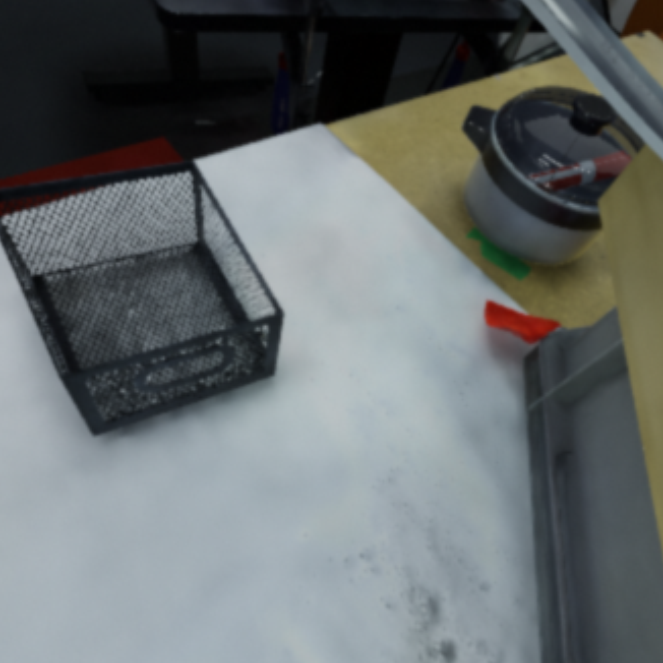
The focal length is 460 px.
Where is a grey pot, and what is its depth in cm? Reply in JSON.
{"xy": [533, 238], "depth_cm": 35.4}
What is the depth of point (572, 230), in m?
0.344
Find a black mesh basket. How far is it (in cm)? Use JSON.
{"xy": [78, 381], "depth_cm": 19.3}
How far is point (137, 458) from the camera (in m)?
0.240
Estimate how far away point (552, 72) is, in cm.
53.7
